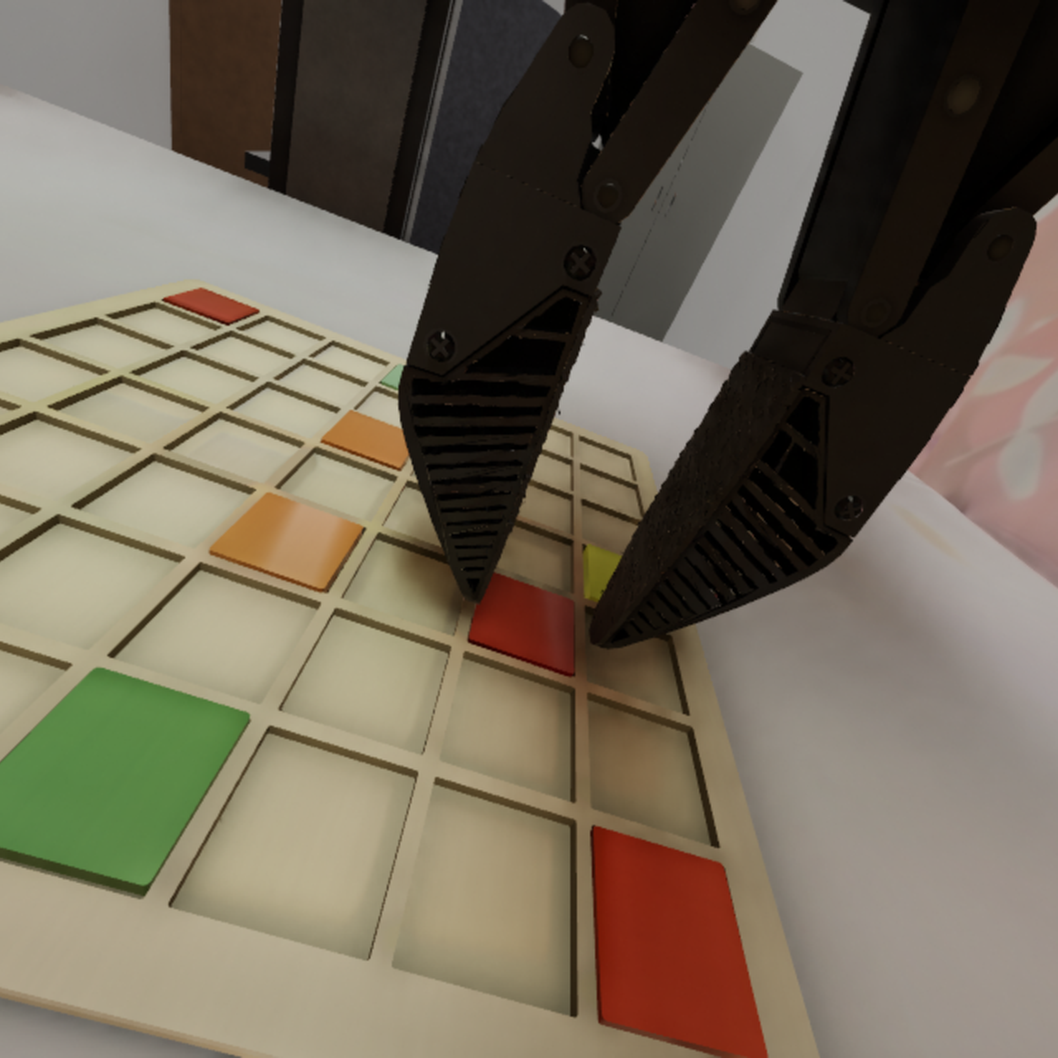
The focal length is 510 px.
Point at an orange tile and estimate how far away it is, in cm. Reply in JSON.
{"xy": [290, 528], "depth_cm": 12.2}
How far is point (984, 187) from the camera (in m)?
0.075
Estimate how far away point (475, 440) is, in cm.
9.1
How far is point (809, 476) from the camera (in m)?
0.092
